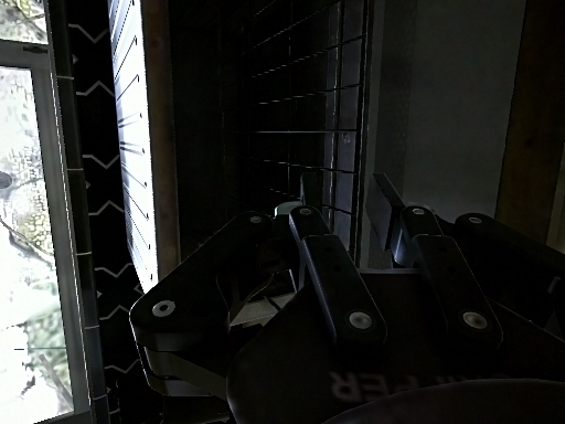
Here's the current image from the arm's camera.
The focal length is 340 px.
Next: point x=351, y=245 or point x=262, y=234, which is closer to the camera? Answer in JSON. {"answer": "point x=262, y=234"}
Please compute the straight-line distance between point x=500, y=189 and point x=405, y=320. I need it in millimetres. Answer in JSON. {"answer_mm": 173}
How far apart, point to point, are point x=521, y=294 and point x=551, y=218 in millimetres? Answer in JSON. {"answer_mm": 112}
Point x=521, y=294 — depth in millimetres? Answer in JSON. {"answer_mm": 111}
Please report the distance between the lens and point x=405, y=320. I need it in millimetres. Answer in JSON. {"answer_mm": 84}
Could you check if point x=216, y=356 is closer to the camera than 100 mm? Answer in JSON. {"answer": true}
